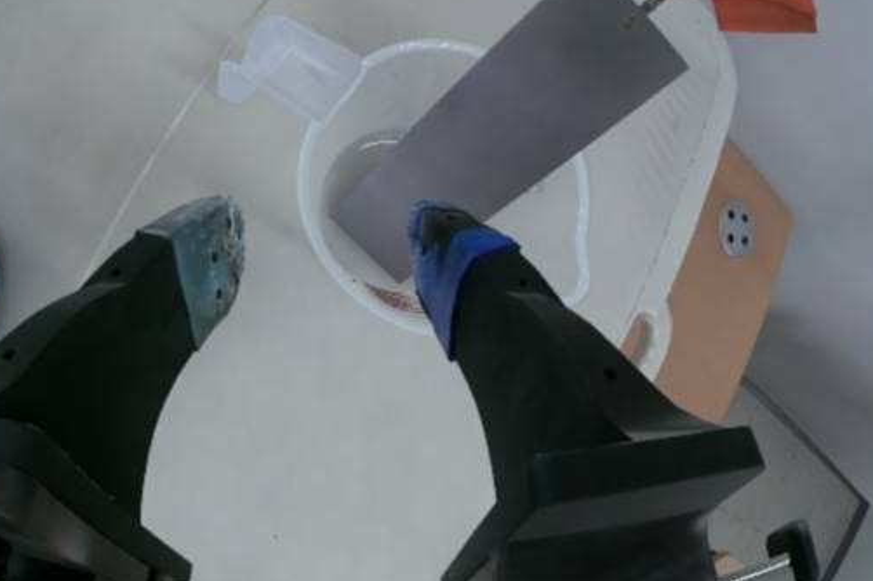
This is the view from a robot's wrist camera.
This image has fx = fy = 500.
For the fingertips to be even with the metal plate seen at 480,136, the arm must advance 53 millimetres.
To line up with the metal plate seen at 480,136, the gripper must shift right.
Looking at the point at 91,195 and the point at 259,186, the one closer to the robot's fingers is the point at 259,186.
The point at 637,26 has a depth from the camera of 118 millimetres.
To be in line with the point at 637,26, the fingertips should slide 87 millimetres to the right.
